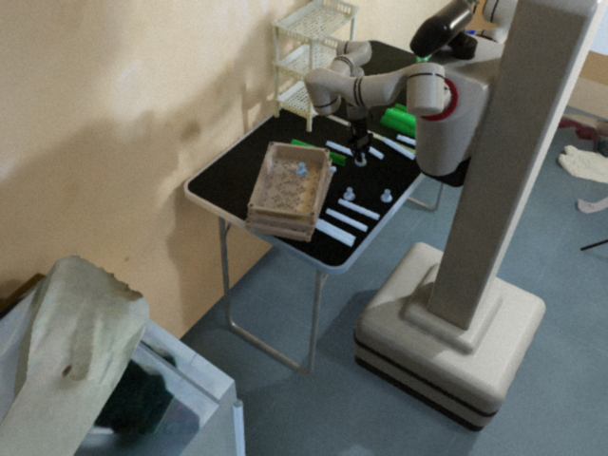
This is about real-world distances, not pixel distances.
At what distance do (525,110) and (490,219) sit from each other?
35.9 centimetres

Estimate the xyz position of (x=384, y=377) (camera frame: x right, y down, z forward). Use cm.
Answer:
(30.0, 55.9, 216.4)

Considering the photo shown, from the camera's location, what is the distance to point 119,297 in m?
1.303

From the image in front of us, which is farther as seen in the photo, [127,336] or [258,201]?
[258,201]

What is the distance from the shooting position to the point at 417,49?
1435mm

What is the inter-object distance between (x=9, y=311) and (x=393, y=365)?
1282mm

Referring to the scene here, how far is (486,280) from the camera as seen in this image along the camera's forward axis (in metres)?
1.766

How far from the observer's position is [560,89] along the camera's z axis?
1.276 m

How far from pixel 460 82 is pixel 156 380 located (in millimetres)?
977

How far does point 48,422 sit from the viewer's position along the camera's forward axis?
1.097m

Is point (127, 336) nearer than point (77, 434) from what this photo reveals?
No

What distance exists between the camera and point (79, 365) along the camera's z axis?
3.873ft

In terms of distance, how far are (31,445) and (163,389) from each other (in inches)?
10.66

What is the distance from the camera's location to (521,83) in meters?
1.317

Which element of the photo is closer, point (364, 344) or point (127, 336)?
point (127, 336)

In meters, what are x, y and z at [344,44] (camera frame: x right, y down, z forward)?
(0.107, -0.487, 1.535)

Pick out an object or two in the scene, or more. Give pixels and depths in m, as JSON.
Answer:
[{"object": "beige cloth", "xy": [47, 406], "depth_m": 1.114}, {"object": "white basket", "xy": [295, 16], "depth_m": 1.948}]

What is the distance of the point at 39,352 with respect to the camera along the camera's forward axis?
3.839ft
